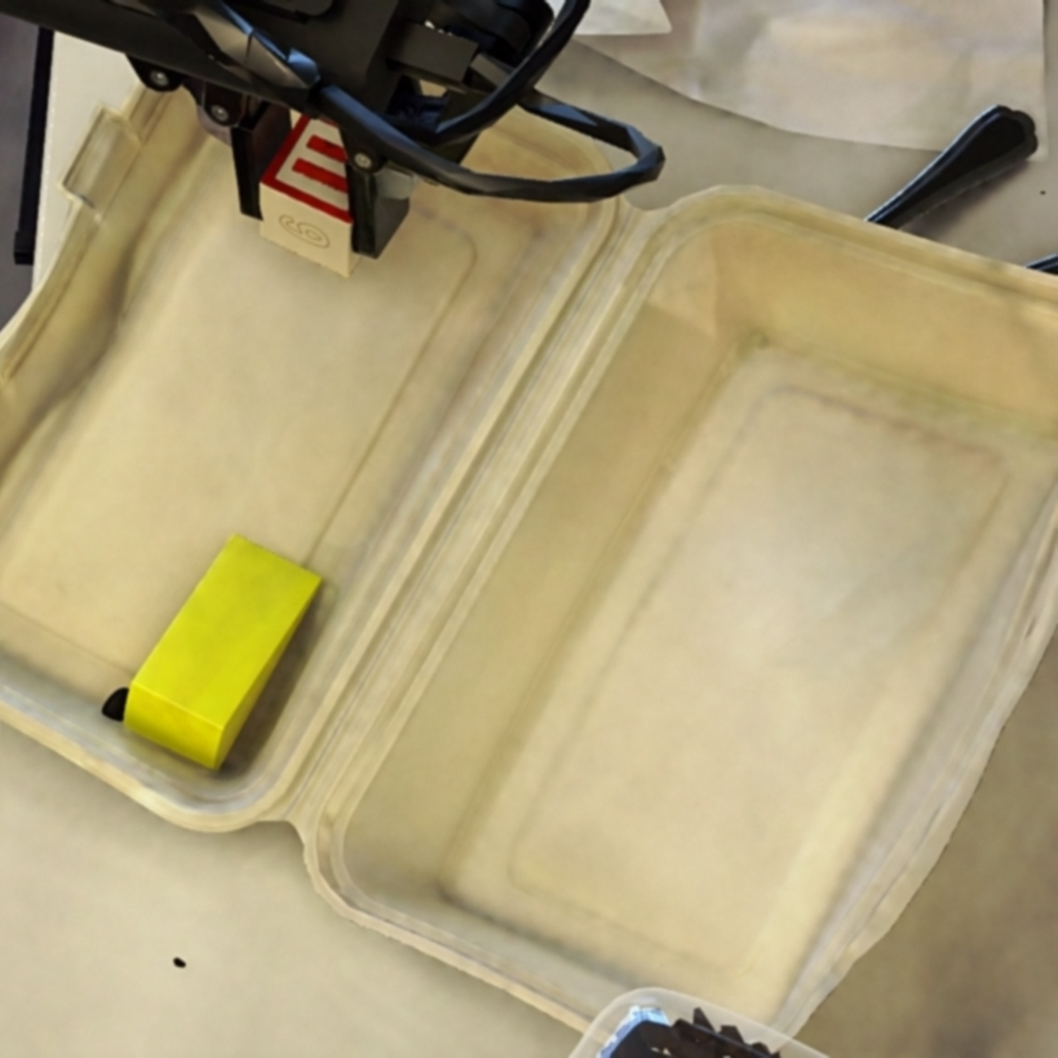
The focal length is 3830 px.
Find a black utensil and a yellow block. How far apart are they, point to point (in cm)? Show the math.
Black utensil: at (974, 152), depth ≈ 117.0 cm
Yellow block: at (201, 675), depth ≈ 106.7 cm
Difference in the image plane ≈ 27.9 cm
Depth difference = 117.0 - 106.7 = 10.3 cm
Total distance = sqrt(difference in the image plane^2 + depth difference^2) = sqrt(27.9^2 + 10.3^2) = 29.7 cm
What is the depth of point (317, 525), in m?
1.10
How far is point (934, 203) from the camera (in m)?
1.16
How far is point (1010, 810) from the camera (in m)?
1.08
